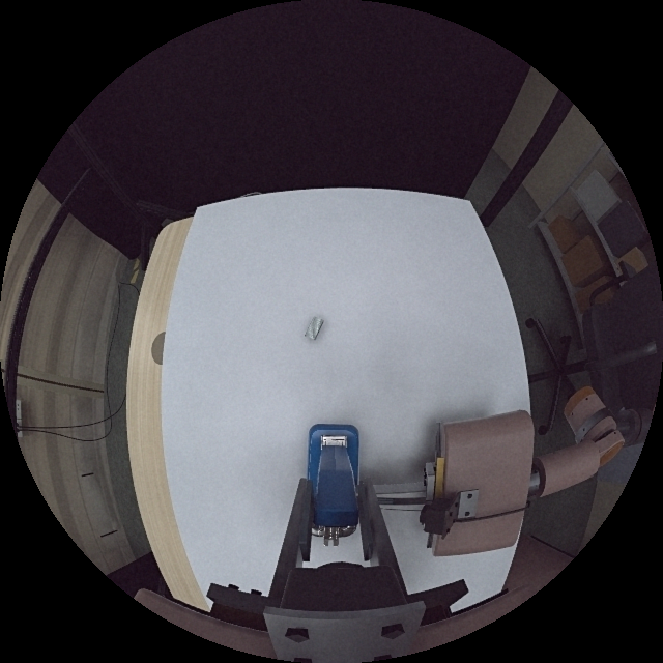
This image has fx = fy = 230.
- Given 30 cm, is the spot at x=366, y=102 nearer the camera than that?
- No.
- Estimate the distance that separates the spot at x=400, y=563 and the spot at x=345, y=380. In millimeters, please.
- That's roughly 256 mm.
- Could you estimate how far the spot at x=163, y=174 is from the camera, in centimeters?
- The camera is 78.5 cm from the spot at x=163, y=174.
